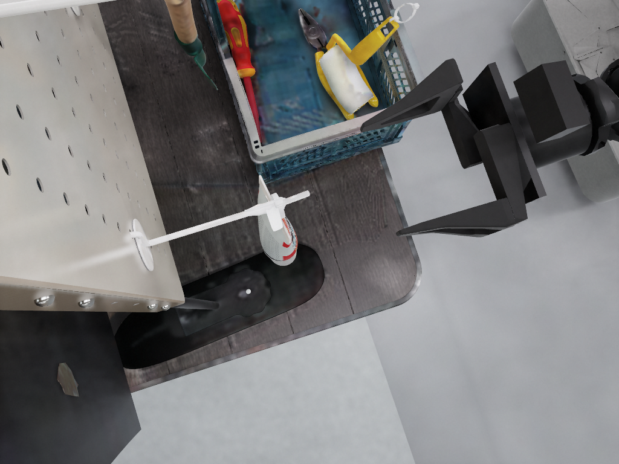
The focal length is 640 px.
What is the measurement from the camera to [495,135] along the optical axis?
0.45 m

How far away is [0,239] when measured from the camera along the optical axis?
184mm

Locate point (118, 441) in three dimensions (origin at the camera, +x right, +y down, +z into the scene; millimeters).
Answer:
(-185, 203, 618)

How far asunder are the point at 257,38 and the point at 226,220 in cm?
49.7

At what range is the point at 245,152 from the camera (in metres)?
0.82

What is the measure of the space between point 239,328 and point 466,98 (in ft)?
1.36

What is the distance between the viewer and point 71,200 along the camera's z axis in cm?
27.0

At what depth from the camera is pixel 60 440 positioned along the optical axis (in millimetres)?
420

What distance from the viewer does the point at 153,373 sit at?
0.78m

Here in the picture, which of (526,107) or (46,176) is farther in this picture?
(526,107)

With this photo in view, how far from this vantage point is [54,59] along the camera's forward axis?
1.049 feet

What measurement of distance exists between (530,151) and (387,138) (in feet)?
1.22

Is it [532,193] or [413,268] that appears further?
[413,268]

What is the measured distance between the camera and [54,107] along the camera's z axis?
0.952ft

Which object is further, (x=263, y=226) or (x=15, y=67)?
(x=263, y=226)

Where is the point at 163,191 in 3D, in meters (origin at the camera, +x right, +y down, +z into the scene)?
(-0.184, -0.052, 0.806)

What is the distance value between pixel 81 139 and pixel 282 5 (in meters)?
0.58
